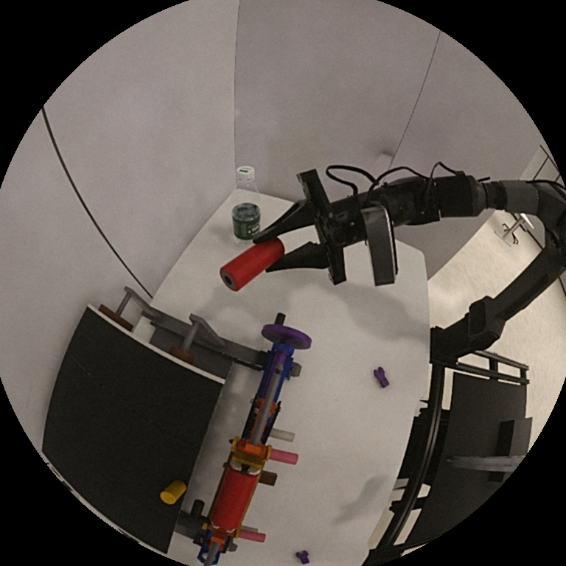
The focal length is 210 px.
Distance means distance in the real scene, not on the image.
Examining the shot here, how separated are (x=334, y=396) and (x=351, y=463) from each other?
13.5 centimetres

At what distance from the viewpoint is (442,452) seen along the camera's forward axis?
0.274 metres

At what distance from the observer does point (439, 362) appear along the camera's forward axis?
386mm

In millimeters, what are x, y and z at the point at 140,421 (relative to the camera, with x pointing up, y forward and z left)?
(-131, 129, 134)

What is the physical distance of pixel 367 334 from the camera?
0.370 m

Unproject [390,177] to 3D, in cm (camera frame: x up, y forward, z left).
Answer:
(27.5, 43.9, -28.1)

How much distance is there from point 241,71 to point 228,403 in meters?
0.665

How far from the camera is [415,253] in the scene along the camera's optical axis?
50.8 centimetres

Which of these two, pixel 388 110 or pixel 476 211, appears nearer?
pixel 476 211

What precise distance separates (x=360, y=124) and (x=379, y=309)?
16.56 inches

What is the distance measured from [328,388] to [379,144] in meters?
0.535

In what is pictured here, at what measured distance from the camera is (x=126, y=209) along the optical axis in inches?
9.07

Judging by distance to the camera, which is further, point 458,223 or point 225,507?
point 458,223

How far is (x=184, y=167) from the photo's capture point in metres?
0.319

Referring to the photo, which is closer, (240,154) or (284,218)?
(284,218)

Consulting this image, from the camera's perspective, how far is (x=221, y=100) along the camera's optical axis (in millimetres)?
304

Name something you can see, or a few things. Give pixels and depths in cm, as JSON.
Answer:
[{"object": "pin", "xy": [275, 457], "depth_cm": 15.2}, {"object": "wheel", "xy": [290, 340], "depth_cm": 26.9}, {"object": "clear water bottle", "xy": [244, 205], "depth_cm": 34.6}, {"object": "roller", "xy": [260, 256], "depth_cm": 21.2}, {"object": "orange mechanical component", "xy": [266, 407], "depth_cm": 17.0}]

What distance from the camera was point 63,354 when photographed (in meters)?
0.156
